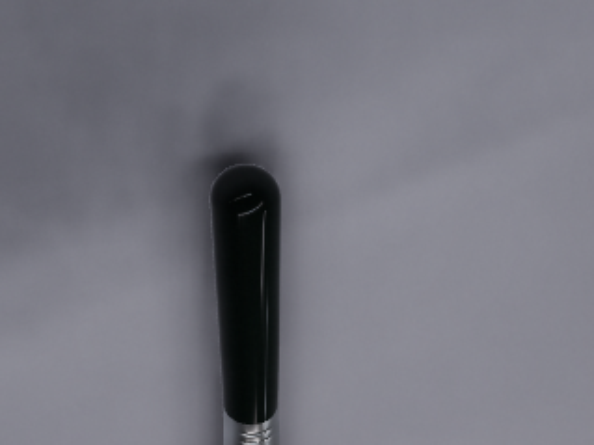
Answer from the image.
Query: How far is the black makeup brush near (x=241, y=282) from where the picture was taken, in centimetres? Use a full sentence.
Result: Measured from the camera, the black makeup brush near (x=241, y=282) is 14.1 cm away.
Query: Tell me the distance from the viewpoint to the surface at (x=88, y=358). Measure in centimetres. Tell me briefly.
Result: The depth of the surface at (x=88, y=358) is 17.2 cm.
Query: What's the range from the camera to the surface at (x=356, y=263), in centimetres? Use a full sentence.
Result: Relative to the camera, the surface at (x=356, y=263) sits at a depth of 16.7 cm.
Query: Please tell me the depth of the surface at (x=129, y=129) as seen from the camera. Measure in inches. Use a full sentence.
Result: The estimated depth of the surface at (x=129, y=129) from the camera is 5.3 in.
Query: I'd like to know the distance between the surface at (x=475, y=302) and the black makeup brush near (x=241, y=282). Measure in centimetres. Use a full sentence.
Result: The distance of the surface at (x=475, y=302) from the black makeup brush near (x=241, y=282) is about 7.8 cm.
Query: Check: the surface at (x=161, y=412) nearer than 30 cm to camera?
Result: Yes
